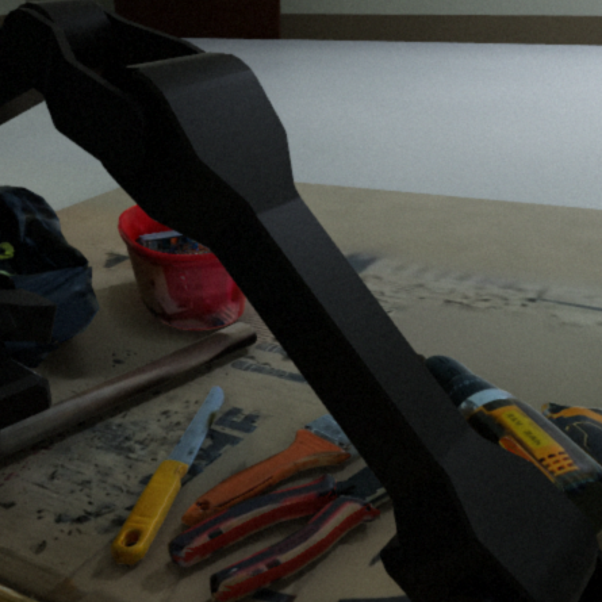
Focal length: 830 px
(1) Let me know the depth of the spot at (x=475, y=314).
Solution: Seen from the camera, the spot at (x=475, y=314) lies at a depth of 91.6 cm.
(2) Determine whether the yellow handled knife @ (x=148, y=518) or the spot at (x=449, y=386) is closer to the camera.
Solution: Of the yellow handled knife @ (x=148, y=518) and the spot at (x=449, y=386), the camera is closer to the yellow handled knife @ (x=148, y=518).
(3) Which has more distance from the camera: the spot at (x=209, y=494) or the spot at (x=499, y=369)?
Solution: Of the spot at (x=499, y=369) and the spot at (x=209, y=494), the one with the larger depth is the spot at (x=499, y=369).
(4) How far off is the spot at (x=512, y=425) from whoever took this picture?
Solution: Measured from the camera, the spot at (x=512, y=425) is 58.6 cm away.
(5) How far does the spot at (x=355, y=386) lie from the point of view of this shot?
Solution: The estimated depth of the spot at (x=355, y=386) from the camera is 37.1 cm.
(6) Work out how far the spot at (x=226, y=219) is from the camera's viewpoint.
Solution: The distance between the lens and the spot at (x=226, y=219) is 38.0 cm.
